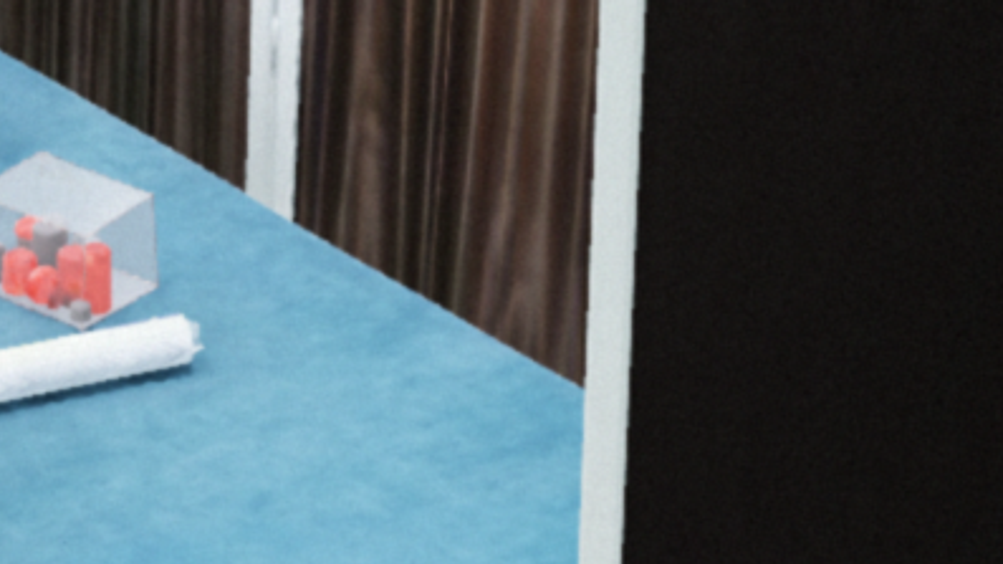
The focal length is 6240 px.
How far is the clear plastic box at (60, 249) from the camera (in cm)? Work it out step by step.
Physical size ≈ 11.3 cm
Edges: (37, 310), (92, 169)
Size in the image = √((92 − 37)² + (310 − 169)²) = 151 px
Distance from the camera = focal length × physical size ÷ size in the image = 6240 × 11.3 ÷ 151 = 467.0 cm
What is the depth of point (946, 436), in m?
3.65
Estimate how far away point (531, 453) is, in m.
4.44
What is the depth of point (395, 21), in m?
5.00
